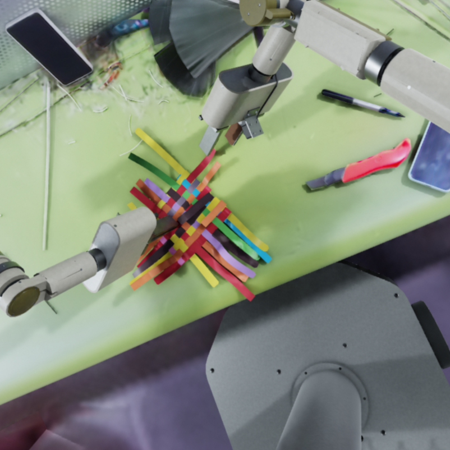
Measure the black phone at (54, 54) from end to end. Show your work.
Real size: about 16.5 cm
Edge pixels: (19, 16), (78, 79)
Size in the image = sqrt((78 - 19)^2 + (79 - 16)^2) = 86 px
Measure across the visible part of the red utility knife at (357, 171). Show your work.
Real size: about 17.2 cm
Edge pixels: (319, 188), (411, 148)
Size in the image = sqrt((411 - 319)^2 + (188 - 148)^2) = 100 px
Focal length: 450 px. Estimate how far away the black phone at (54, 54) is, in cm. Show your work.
Distance = focal length * real size / size in the image = 450 * 16.5 / 86 = 86.3 cm
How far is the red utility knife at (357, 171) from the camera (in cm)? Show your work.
Distance = focal length * real size / size in the image = 450 * 17.2 / 100 = 77.4 cm
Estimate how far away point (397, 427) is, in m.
1.104
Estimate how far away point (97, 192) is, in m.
0.918
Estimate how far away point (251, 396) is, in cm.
119.2
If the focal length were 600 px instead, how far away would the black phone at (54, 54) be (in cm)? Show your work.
Distance = focal length * real size / size in the image = 600 * 16.5 / 86 = 115.1 cm
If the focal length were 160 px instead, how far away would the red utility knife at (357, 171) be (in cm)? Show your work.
Distance = focal length * real size / size in the image = 160 * 17.2 / 100 = 27.5 cm
